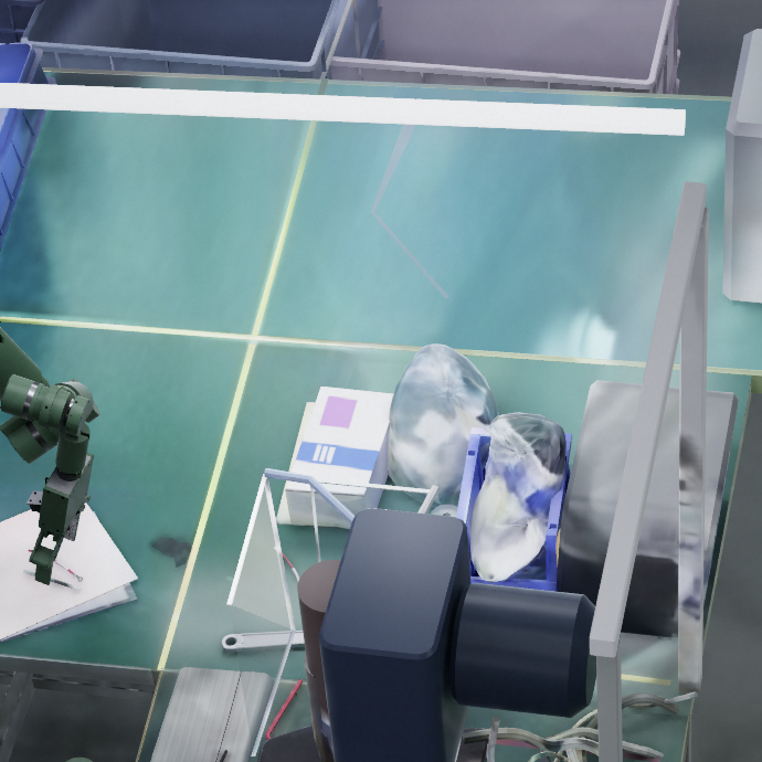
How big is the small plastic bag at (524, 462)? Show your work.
Actual size ≈ 17.0 cm
Edge pixels: (519, 525), (529, 414)
Apparent size = sqrt((529 - 519)^2 + (525 - 414)^2) = 111 px
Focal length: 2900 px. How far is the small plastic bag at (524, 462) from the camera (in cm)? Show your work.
Depth = focal length * actual size / apparent size = 2900 * 17.0 / 111 = 444.1 cm
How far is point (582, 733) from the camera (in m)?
4.12
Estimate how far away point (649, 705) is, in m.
4.19
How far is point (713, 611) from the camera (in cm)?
539.7
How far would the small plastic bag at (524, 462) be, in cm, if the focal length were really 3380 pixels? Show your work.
Depth = focal length * actual size / apparent size = 3380 * 17.0 / 111 = 517.7 cm
